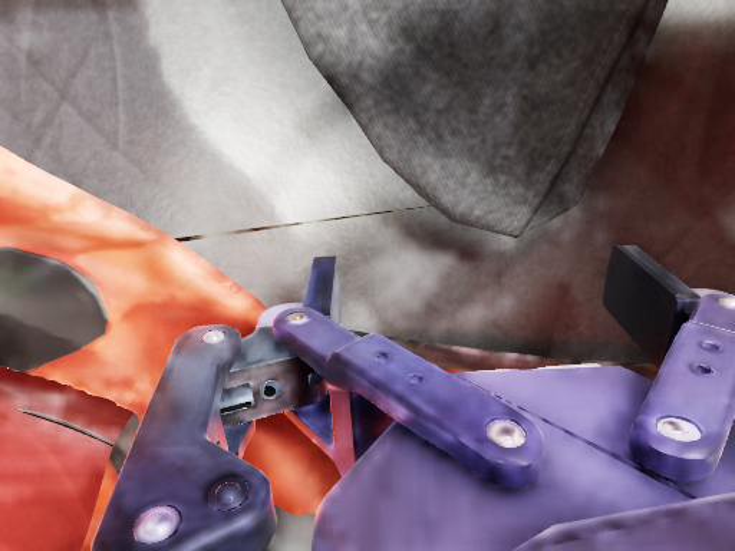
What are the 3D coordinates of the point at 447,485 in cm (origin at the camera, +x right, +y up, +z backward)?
(1.2, -3.1, -7.4)

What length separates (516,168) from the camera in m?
0.147

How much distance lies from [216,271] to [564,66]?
0.113 meters

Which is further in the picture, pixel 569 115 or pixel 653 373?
pixel 653 373

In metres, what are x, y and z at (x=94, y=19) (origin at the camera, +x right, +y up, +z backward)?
(-0.092, 0.086, -0.167)

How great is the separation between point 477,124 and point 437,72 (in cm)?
1.9

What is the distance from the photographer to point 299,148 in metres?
0.174

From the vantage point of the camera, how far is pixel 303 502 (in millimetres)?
130

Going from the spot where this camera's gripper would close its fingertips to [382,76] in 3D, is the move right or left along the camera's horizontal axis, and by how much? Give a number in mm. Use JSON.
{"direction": "left", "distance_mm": 29}

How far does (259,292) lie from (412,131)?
0.263ft

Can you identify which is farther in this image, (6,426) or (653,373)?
(653,373)

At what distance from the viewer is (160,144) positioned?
6.79 inches

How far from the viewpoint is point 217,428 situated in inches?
3.64

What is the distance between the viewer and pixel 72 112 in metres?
0.172

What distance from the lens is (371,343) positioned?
97mm

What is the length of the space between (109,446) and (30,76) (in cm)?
12.7

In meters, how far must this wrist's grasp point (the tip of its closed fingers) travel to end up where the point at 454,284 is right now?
0.010

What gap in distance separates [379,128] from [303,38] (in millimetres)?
35

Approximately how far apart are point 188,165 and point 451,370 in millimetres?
117

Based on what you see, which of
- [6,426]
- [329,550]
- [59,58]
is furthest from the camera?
[59,58]

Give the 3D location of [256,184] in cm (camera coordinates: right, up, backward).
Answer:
(-3.9, 3.2, -17.6)

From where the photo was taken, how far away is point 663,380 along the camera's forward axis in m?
0.084

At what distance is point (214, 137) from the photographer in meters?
0.172

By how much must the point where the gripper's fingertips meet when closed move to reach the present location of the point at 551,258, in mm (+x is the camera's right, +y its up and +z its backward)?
(34, 2, -8)

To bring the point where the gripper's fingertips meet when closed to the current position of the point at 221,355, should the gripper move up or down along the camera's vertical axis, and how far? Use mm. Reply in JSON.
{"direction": "down", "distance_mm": 21}

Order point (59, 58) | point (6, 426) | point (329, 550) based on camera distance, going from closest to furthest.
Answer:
point (329, 550), point (6, 426), point (59, 58)

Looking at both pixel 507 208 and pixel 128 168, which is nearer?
pixel 507 208
